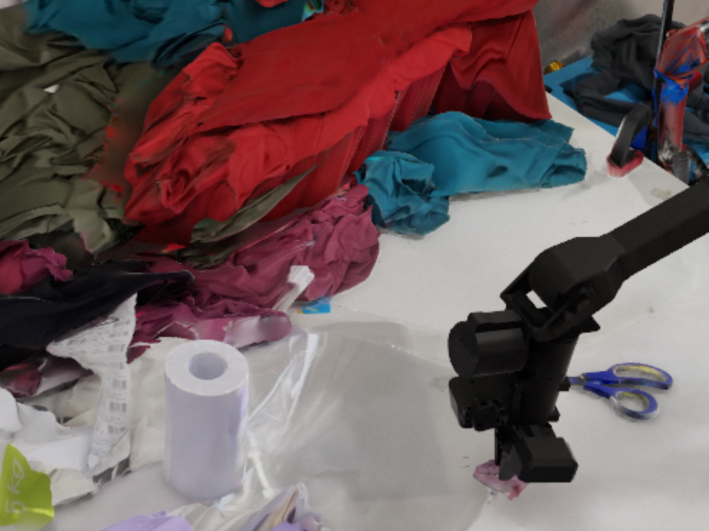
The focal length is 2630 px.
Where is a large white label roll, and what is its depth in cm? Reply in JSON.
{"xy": [205, 376], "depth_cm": 283.6}
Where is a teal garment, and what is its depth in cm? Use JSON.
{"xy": [440, 157], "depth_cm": 330.2}
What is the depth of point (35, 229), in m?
3.114
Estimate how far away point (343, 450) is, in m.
2.945
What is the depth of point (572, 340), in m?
2.639
